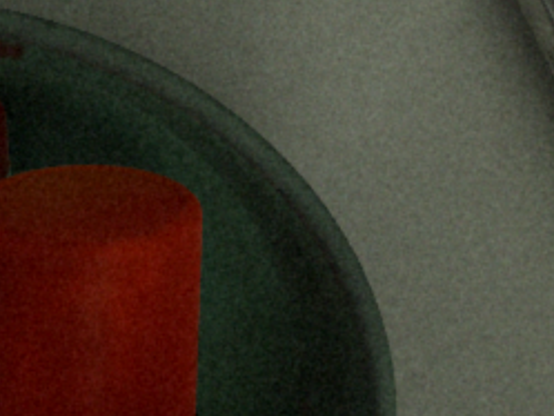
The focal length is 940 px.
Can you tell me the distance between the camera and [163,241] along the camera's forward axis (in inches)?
5.06

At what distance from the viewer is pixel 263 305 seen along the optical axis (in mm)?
204

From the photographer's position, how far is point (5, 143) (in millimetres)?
185

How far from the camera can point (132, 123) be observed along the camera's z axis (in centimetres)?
19.9

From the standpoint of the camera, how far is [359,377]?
0.173 m

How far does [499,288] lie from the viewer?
0.877ft

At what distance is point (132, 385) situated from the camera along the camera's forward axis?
0.436ft

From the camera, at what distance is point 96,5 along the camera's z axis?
8.62 inches

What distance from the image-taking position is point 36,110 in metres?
0.208

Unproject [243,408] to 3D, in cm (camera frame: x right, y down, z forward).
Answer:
(-0.8, 4.6, 21.7)

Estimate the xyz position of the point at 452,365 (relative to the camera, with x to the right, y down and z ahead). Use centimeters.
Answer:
(4.8, 4.5, 27.6)
